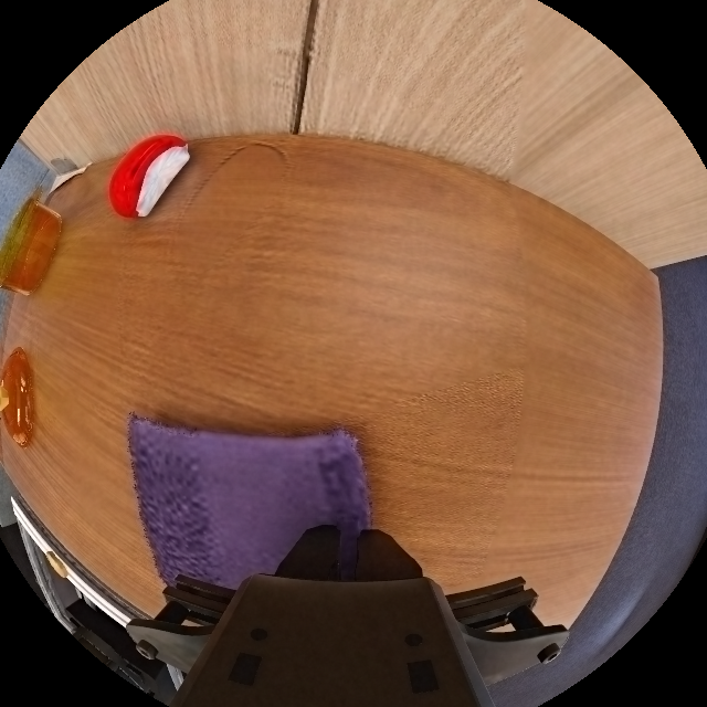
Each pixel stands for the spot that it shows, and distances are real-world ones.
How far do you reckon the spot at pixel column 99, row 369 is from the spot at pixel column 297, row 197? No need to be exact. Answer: roughly 0.14 metres
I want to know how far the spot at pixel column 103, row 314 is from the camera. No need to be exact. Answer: roughly 0.11 metres
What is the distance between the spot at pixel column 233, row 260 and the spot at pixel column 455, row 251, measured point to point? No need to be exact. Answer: roughly 0.10 metres
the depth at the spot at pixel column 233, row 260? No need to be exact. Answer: roughly 0.11 metres
